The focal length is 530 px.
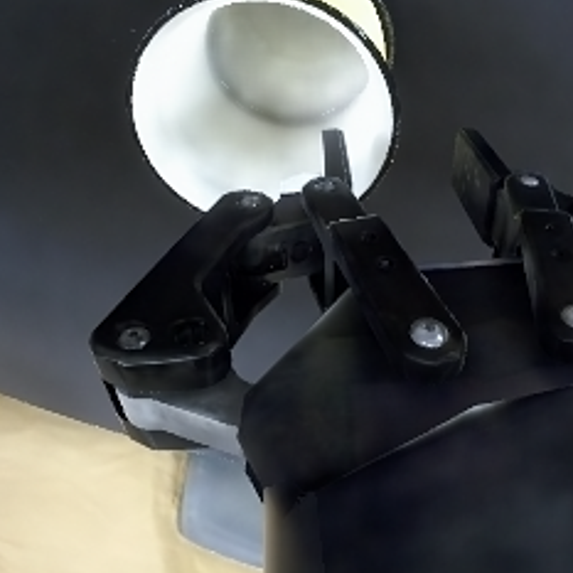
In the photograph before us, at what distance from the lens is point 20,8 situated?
0.823 ft

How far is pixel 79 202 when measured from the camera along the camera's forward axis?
351 mm

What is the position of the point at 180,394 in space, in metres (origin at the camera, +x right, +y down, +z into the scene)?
(-0.018, 0.019, 0.088)

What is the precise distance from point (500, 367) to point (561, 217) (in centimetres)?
4.1

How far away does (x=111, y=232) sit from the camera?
0.366m

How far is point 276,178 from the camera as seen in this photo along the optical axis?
217 mm

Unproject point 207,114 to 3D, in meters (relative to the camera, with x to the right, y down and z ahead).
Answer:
(-0.035, -0.075, 0.223)

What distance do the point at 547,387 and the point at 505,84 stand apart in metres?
0.222

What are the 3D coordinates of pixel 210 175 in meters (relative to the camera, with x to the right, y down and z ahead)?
(-0.031, -0.044, 0.207)

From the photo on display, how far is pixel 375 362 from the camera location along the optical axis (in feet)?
0.271

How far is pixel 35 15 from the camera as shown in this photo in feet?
0.832

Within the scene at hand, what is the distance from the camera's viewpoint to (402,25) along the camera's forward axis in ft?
0.764

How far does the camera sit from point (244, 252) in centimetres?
12.3

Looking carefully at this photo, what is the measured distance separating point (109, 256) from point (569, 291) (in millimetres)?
354

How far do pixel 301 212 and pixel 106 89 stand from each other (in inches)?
8.43

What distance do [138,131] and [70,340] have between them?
0.354 meters

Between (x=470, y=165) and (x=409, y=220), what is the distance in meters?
0.173

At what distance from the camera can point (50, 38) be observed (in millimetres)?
263
